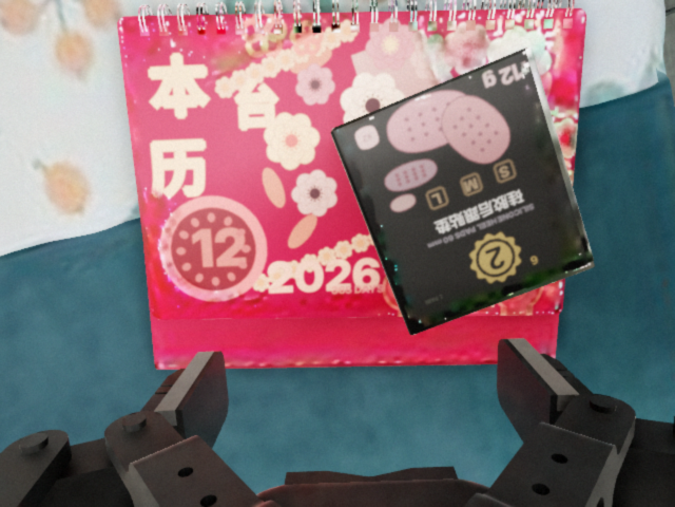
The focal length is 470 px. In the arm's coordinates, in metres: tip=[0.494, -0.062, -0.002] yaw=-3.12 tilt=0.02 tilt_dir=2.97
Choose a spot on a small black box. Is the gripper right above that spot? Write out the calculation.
Small black box: pixel (459, 177)
Spot straight below the gripper: (351, 291)
Gap right in the image ≈ 0.040 m
Gap up in the image ≈ 0.057 m
Image right, in the arm's axes = (cos(yaw), sin(yaw)) = (cos(-3.12), sin(-3.12)) = (-1.000, -0.022)
Image up, in the arm's axes = (-sin(yaw), cos(yaw)) = (0.022, -1.000)
Move = gap right · image right + gap up · image up = 0.040 · (-1.000, -0.022) + 0.057 · (0.022, -1.000) = (-0.039, -0.058) m
Goal = tip + move = (0.494, -0.062) + (-0.039, -0.058) = (0.455, -0.120) m
Distance to move = √((-0.039)² + (-0.058)²) = 0.070 m
Lined up (within 0.02 m)? 0.070 ≥ 0.02, so no
